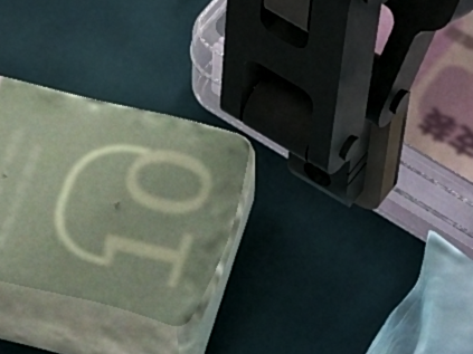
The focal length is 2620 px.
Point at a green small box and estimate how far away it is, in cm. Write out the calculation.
Location: (110, 283)
Endpoints: (26, 344), (90, 98)
Span in the image = √((90 − 26)² + (344 − 98)²) = 254 px
Real span ≈ 5.4 cm
Distance from the camera = focal length × real span ÷ span in the image = 2620 × 5.4 ÷ 254 = 55.7 cm
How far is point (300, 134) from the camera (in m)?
0.48
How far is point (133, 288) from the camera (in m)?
0.53
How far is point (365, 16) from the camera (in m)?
0.45
